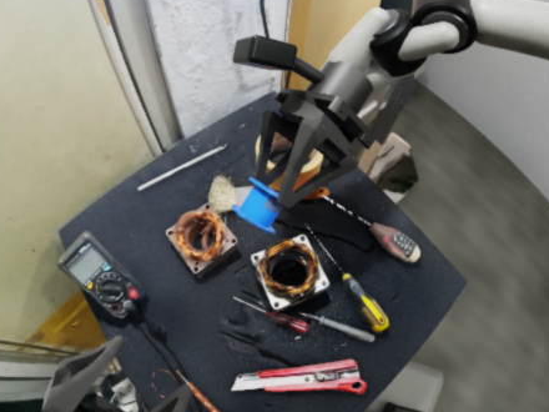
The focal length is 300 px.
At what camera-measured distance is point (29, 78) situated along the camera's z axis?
261mm

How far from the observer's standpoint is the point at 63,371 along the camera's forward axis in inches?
7.30

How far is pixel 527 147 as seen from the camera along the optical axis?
1290mm

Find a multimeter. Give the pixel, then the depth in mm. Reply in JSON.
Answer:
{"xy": [106, 290], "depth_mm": 347}

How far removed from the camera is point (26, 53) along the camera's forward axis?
0.237 m

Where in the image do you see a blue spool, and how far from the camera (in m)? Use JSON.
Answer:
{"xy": [268, 209], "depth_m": 0.283}

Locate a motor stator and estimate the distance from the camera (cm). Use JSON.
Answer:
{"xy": [220, 244], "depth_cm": 39.2}

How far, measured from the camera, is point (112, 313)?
36.3 centimetres

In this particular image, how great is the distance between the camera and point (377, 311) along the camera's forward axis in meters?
0.371

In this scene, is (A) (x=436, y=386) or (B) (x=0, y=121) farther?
(A) (x=436, y=386)

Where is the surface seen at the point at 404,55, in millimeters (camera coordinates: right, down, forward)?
(117, -140, 239)

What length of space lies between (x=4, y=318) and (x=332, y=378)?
2.234 ft

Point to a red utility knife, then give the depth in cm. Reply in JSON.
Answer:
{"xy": [348, 371], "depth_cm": 35.1}

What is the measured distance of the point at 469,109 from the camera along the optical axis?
1.497 metres

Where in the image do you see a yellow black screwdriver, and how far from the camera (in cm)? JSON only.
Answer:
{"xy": [372, 313], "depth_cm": 37.0}

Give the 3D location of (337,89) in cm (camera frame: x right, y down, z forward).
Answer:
(5.6, -10.7, 26.0)

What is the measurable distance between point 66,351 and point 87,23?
0.899 m

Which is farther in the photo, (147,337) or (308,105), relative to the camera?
(147,337)

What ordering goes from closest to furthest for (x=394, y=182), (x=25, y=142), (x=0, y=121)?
1. (x=0, y=121)
2. (x=25, y=142)
3. (x=394, y=182)

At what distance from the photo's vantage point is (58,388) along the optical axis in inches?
6.09

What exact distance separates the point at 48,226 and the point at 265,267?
0.394 meters

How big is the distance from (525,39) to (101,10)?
446 millimetres
